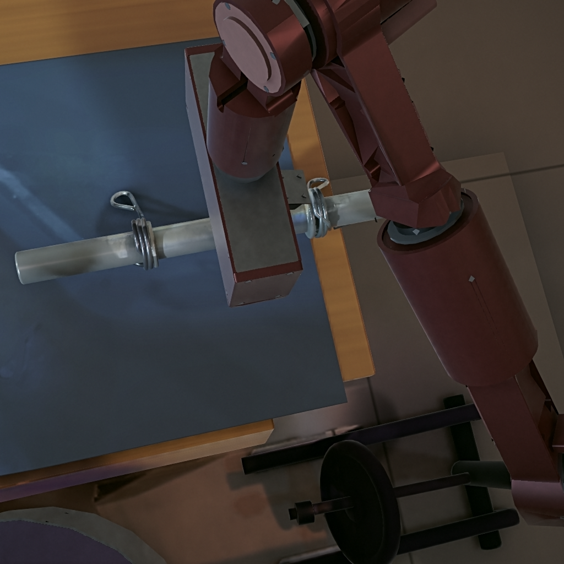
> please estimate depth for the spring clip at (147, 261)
Around 60.8 cm
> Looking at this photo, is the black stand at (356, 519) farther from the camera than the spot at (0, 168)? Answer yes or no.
Yes
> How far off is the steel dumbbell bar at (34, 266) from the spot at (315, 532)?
Around 93.2 cm
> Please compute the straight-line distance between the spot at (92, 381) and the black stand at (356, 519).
Around 72.1 cm
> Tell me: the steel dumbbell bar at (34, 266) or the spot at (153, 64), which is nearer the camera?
The steel dumbbell bar at (34, 266)
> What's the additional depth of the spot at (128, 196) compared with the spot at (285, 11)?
Around 37.0 cm
